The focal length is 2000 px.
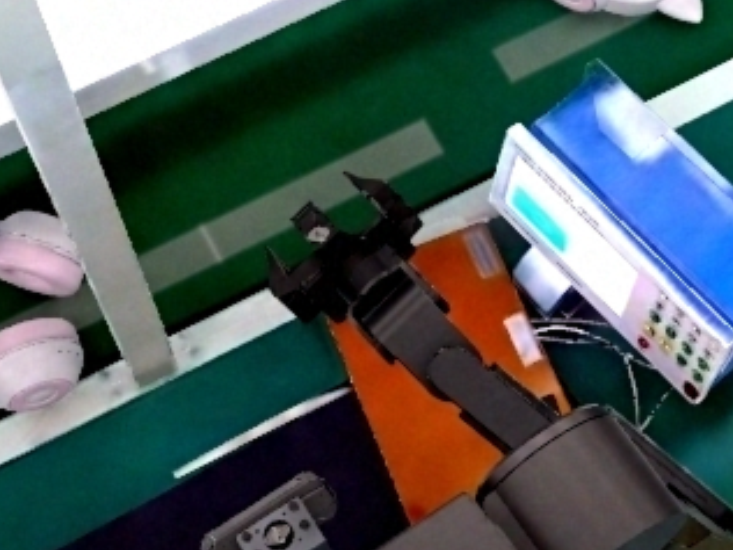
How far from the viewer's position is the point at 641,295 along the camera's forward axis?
183.5 centimetres

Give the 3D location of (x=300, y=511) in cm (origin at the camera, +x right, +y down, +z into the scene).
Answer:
(-4.4, 15.9, 135.5)

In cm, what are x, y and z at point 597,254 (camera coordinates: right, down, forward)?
(21.5, -2.0, 185.5)

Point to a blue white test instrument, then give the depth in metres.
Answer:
(715,286), 1.779 metres

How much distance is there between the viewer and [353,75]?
2093 millimetres

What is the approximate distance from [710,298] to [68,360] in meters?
0.605

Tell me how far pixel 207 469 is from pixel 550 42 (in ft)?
1.890

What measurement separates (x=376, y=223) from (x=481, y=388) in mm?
184

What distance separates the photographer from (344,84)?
82.24 inches

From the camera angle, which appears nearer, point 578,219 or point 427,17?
point 578,219

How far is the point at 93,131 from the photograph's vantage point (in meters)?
2.082

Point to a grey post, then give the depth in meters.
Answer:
(119, 284), 1.749 meters

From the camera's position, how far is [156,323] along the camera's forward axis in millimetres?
1853

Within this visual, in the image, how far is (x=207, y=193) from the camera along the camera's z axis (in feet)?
6.717

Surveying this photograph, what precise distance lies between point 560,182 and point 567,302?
0.171 meters

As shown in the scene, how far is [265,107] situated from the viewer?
2083 mm

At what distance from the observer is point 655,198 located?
5.971ft

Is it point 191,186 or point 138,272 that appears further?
point 191,186

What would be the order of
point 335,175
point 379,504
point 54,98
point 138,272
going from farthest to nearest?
point 335,175 > point 379,504 > point 138,272 > point 54,98
